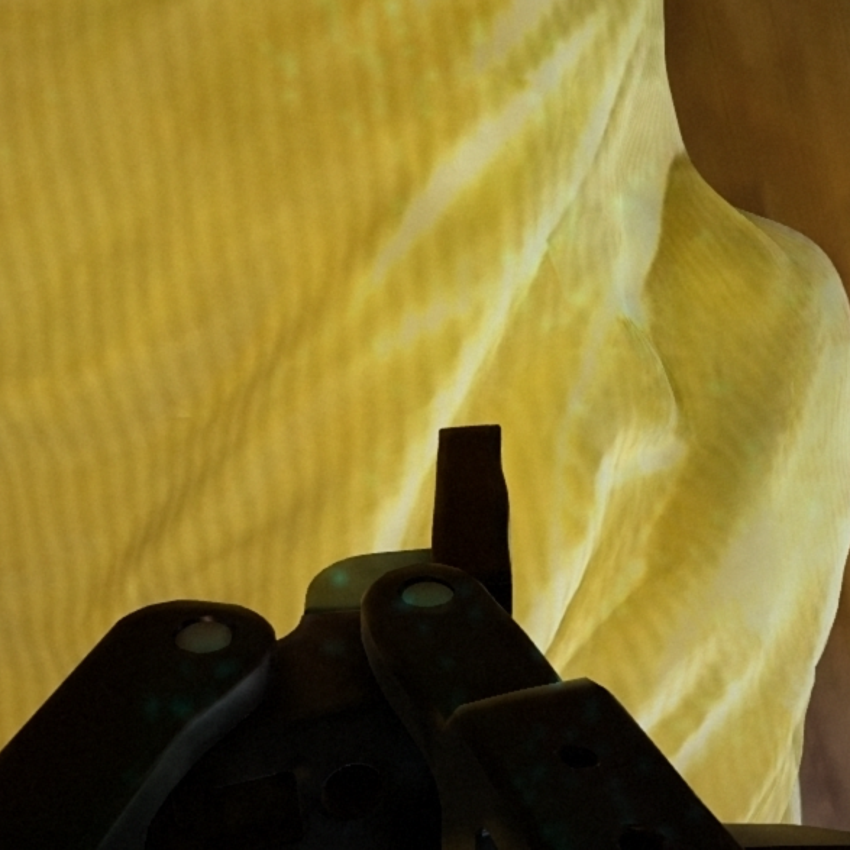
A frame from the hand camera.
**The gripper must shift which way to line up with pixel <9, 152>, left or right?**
left

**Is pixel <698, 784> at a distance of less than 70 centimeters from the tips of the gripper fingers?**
yep

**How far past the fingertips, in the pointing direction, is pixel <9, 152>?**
about 24.6 centimeters

